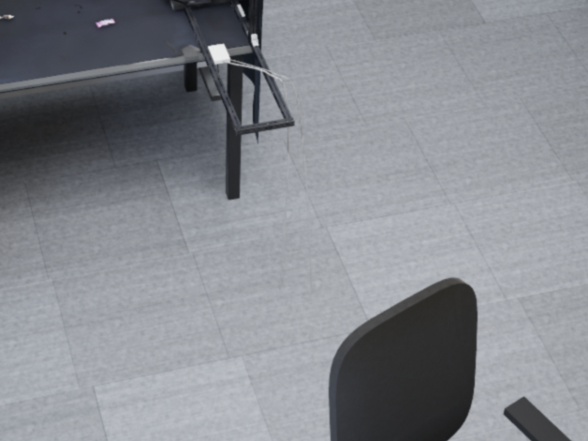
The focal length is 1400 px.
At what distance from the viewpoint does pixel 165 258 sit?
194.18 inches

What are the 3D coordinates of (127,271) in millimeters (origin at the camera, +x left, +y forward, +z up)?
(581, 4880, -180)

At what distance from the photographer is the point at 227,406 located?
448.7 cm

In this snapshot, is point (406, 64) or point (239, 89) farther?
point (406, 64)

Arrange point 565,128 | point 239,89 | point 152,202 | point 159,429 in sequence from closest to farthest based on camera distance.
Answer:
point 159,429
point 239,89
point 152,202
point 565,128

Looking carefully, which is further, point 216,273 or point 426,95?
point 426,95

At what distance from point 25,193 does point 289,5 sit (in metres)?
1.552

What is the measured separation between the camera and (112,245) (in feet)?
16.291

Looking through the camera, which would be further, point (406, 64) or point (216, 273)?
point (406, 64)

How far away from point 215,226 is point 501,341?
3.631 feet

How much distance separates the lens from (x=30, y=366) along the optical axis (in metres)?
4.565

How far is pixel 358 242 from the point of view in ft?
16.515

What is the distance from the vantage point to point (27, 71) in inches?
176.05

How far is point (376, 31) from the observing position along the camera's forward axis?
5916 millimetres

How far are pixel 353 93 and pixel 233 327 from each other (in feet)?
4.359

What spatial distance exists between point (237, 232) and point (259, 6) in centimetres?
89.2

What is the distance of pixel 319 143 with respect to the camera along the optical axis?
5398 millimetres

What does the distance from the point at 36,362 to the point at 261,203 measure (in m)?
1.065

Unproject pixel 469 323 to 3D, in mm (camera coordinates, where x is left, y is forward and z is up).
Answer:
(-442, 3525, -259)

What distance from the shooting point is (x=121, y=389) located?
4.515m

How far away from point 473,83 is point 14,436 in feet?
7.949

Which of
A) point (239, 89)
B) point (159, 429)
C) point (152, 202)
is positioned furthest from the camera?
point (152, 202)

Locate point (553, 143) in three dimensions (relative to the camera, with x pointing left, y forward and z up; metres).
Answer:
(-1.013, 5.459, 0.299)
